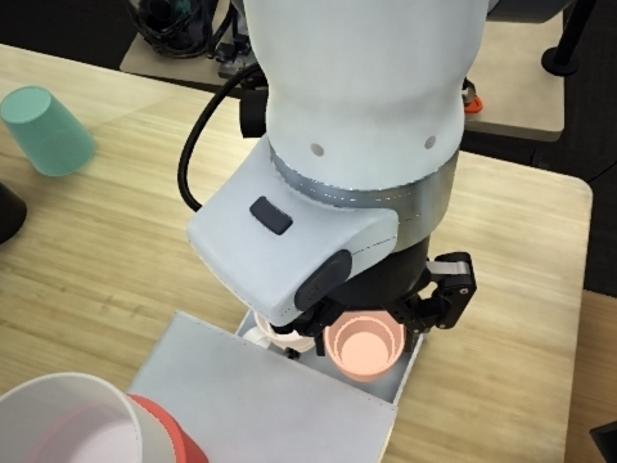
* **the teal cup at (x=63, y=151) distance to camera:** 591 millimetres
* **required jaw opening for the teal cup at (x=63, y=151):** 67 millimetres
